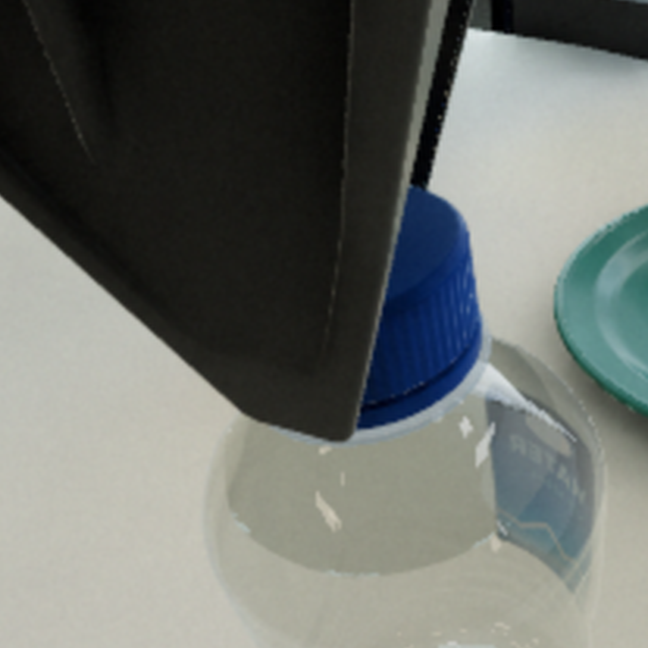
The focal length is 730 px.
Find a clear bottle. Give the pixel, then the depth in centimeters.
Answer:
[402,608], 8.2 centimeters

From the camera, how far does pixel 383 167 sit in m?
0.049

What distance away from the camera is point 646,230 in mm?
328

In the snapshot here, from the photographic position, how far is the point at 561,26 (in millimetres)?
564

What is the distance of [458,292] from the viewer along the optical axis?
0.079 meters

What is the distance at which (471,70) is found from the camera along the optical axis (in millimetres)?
560

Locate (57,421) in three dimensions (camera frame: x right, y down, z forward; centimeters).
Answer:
(-11.4, 4.6, 32.9)

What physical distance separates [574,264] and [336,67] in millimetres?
284

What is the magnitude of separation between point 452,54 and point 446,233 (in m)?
0.020

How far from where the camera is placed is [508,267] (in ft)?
1.148

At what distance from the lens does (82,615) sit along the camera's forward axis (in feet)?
0.787

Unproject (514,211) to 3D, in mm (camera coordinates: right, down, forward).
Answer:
(103, -56, 390)

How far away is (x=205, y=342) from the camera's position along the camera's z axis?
73 mm
